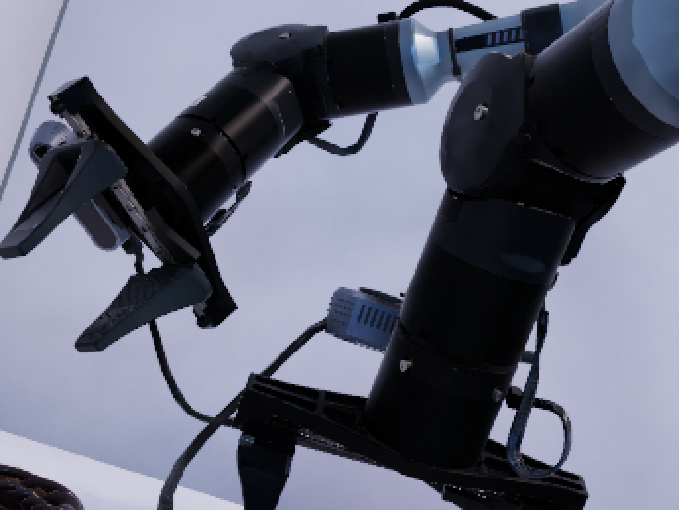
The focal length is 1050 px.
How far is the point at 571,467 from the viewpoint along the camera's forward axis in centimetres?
90.0

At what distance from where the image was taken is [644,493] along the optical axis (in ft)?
2.922

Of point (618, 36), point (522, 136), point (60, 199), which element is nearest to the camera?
point (618, 36)

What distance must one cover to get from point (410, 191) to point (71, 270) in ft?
1.015

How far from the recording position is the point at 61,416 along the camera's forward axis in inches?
37.57

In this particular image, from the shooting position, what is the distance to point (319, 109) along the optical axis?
0.698 meters

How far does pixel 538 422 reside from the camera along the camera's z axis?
2.975ft

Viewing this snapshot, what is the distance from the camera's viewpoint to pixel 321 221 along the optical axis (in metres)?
0.945

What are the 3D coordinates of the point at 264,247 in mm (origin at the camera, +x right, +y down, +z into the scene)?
(-65, -7, 949)

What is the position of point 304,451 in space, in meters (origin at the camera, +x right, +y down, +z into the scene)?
(-0.030, 0.173, 0.928)

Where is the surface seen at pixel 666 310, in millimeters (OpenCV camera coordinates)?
(289, 49, 903)

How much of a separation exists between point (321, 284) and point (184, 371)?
14.3cm

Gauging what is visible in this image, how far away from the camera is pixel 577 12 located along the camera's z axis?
25.49 inches

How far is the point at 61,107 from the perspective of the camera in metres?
0.582

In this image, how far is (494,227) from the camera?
16.37 inches

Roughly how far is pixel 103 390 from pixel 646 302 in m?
0.487

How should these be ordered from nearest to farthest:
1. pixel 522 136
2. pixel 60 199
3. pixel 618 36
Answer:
pixel 618 36 → pixel 522 136 → pixel 60 199

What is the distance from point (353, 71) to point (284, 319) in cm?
32.3

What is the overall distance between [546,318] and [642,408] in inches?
19.15

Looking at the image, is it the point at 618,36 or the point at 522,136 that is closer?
the point at 618,36

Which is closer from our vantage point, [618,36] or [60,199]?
[618,36]

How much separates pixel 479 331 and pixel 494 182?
0.209 ft
